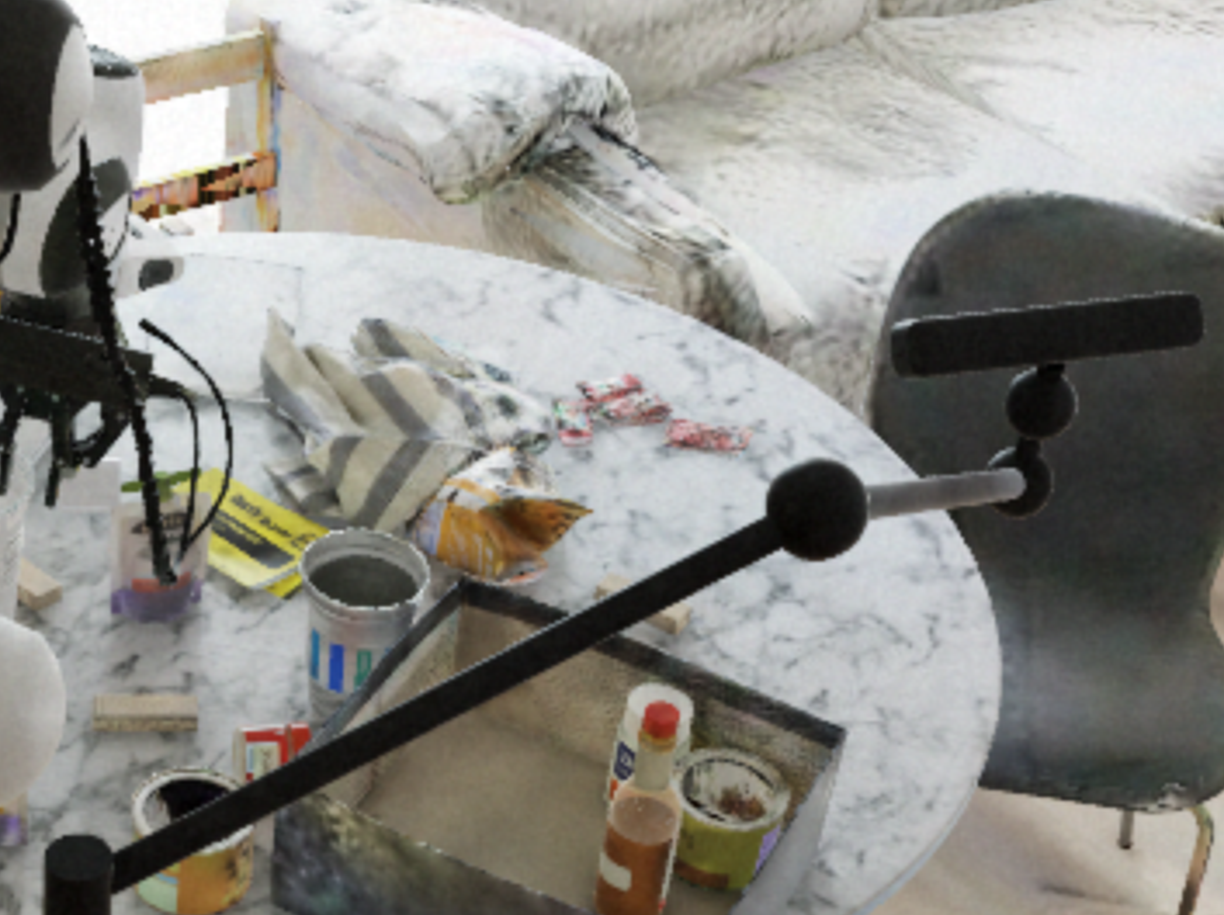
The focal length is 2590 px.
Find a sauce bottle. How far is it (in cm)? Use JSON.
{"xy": [632, 868], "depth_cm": 174.8}
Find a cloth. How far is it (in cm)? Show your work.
Position in the image: (386, 462)
Opposite edges: (267, 412), (550, 446)
Size in the image = √((550 - 267)² + (446 - 412)²) = 285 px
Physical size ≈ 24.7 cm
Depth = focal length × physical size / size in the image = 2590 × 24.7 / 285 = 224.5 cm
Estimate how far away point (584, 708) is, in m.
1.909
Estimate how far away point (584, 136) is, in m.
3.230
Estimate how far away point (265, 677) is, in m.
1.963
